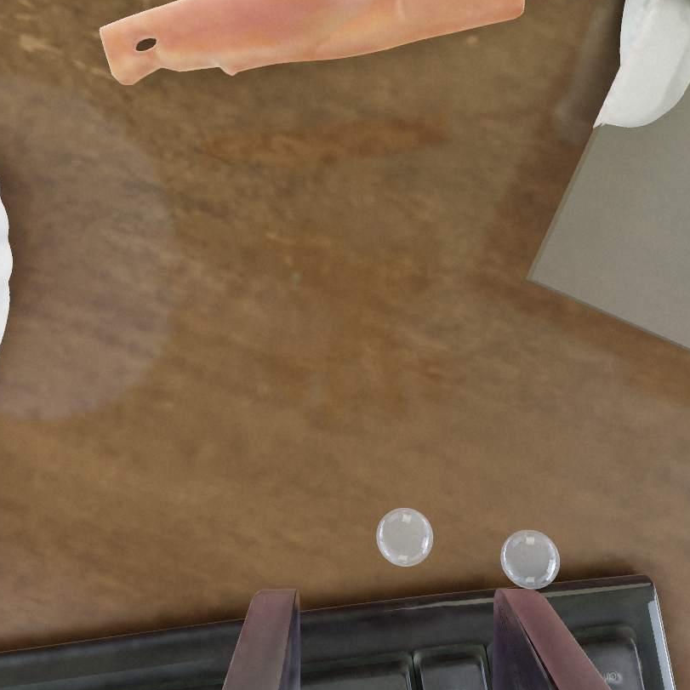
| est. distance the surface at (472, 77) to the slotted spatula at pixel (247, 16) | 78 millimeters. |
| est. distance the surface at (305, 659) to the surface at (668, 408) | 148 millimeters. |
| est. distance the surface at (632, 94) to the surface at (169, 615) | 214 millimeters. |
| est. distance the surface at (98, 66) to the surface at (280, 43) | 82 millimeters. |
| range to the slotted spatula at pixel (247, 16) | 90 millimeters. |
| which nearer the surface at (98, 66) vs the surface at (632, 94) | The surface at (632, 94). |
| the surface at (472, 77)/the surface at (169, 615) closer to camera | The surface at (472, 77). |
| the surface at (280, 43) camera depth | 93 millimeters. |
